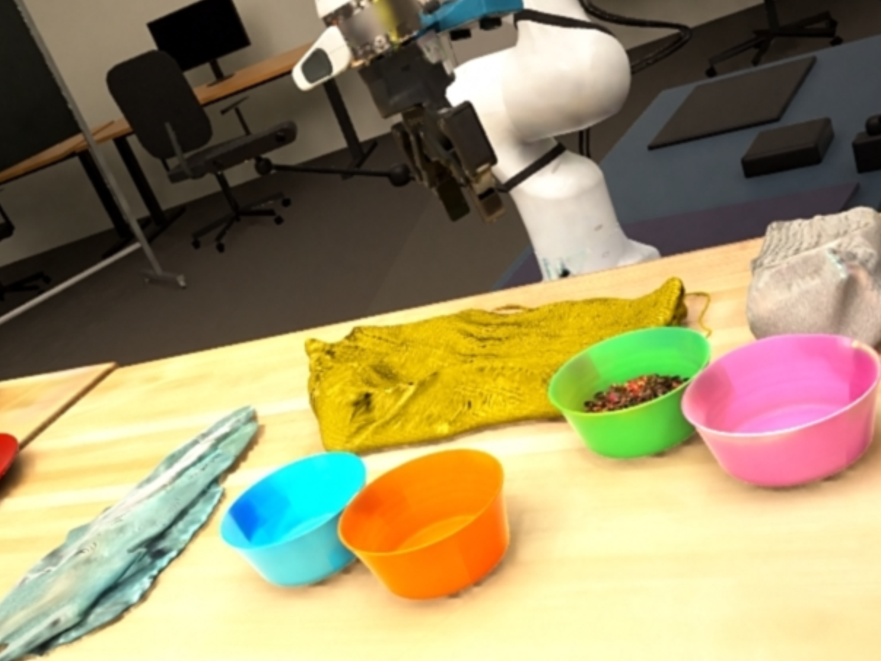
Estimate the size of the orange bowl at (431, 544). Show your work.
Real size ≈ 10.1 cm
Edge pixels: (363, 561), (503, 491)
Size in the image = √((503 - 363)² + (561 - 491)²) = 157 px
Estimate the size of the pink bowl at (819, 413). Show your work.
Real size ≈ 11.3 cm
Edge pixels: (682, 410), (875, 410)
Size in the image = 875 - 682 = 193 px
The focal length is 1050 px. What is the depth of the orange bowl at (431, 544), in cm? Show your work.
Depth = focal length · real size / size in the image = 1050 · 10.1 / 157 = 67.5 cm
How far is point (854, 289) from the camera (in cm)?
73.3
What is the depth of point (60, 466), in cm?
119.5
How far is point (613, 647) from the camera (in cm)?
58.4
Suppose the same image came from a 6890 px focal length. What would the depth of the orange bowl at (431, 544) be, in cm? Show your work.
Depth = focal length · real size / size in the image = 6890 · 10.1 / 157 = 443.2 cm
